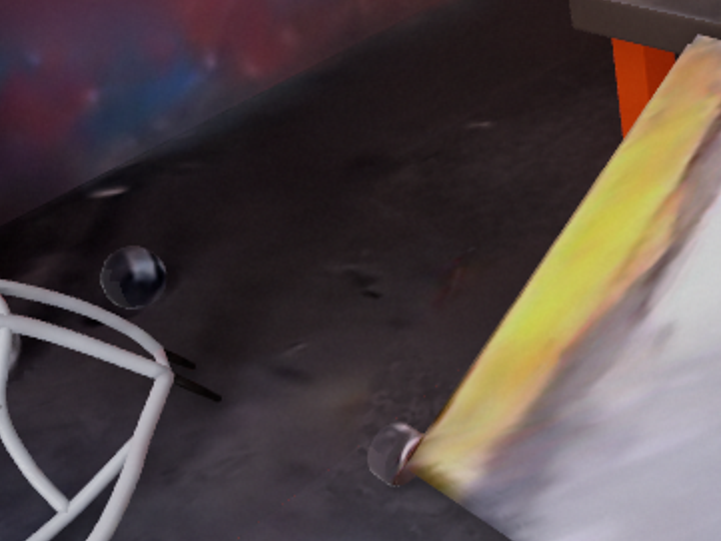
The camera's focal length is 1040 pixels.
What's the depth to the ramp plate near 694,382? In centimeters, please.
56.2
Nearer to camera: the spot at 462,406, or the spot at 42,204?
spot at 462,406
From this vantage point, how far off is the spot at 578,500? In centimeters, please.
57.3
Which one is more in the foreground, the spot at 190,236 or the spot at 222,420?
spot at 222,420
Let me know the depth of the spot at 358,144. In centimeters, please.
106.9
